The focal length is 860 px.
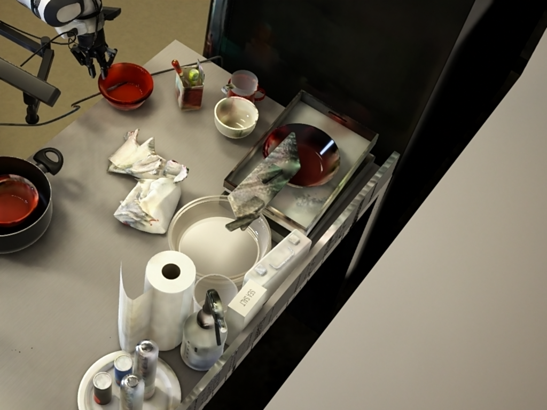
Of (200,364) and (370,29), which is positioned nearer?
(200,364)

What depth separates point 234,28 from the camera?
2.609m

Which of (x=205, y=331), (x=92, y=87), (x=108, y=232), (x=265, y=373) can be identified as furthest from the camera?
(x=92, y=87)

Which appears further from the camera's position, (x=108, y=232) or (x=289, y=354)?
(x=289, y=354)

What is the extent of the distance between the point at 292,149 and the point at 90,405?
86.2 cm

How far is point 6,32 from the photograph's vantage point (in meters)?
2.183

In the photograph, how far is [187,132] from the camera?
2477 mm

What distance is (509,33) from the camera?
310.5cm

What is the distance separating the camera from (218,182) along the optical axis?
2.387 metres

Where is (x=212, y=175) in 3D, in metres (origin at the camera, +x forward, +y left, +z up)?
(2.400, 0.169, 0.083)

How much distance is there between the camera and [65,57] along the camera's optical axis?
3838mm

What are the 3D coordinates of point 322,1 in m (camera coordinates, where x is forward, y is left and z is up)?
(2.337, -0.134, 0.551)

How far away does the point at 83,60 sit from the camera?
2428 millimetres

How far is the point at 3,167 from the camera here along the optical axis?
2232 millimetres

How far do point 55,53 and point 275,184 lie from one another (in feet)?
6.375

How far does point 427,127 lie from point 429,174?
3.172ft

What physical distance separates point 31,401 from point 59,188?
602 millimetres
